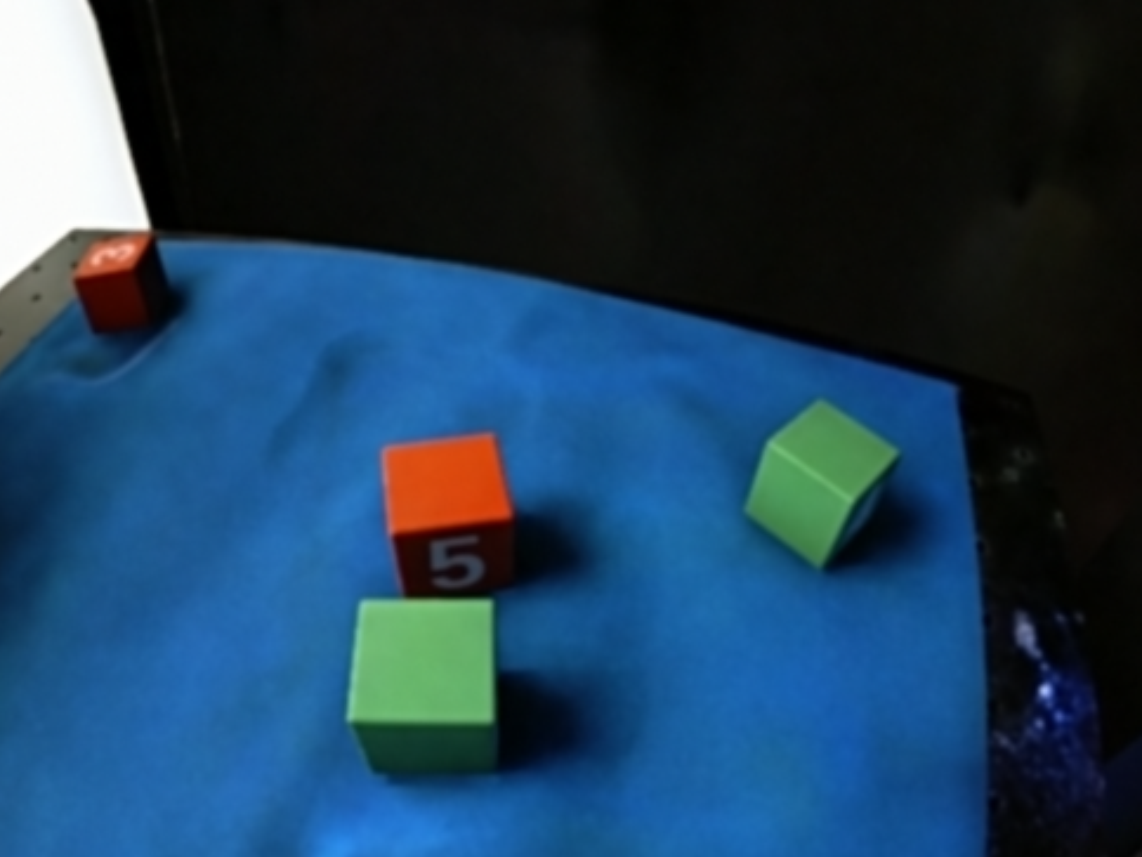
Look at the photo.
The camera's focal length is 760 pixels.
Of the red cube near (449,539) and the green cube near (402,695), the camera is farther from the red cube.
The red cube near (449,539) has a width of 0.03 metres.
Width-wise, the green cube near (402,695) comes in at 0.03 metres.
